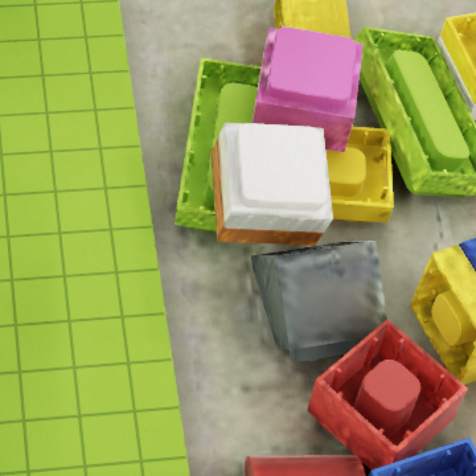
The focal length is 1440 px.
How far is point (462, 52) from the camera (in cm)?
49.0
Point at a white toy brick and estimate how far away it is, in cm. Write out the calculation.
Position in the image: (263, 171)
Edges: (299, 244), (304, 127)
Span in pixels = sqrt((304 - 299)**2 + (244 - 127)**2) = 117 px
Physical span ~ 3.7 cm
Distance from the camera = focal length * physical span / span in pixels = 1440 * 3.7 / 117 = 45.5 cm
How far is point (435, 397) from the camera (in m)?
0.431
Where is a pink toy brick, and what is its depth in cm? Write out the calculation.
Position in the image: (296, 64)
Edges: (259, 80), (356, 96)
Span in pixels = sqrt((356 - 259)**2 + (96 - 80)**2) = 98 px
Physical span ~ 3.2 cm
Distance from the camera = focal length * physical span / span in pixels = 1440 * 3.2 / 98 = 47.0 cm
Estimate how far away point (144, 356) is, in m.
0.434
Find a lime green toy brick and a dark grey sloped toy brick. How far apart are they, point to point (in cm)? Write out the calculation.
Lime green toy brick: at (442, 138), depth ~ 47.5 cm
Dark grey sloped toy brick: at (327, 306), depth ~ 43.6 cm
Difference in the image plane ~ 6.8 cm
Depth difference = 47.5 - 43.6 = 3.9 cm
Distance = sqrt(difference in the image plane**2 + depth difference**2) = sqrt(6.8**2 + 3.9**2) = 7.8 cm
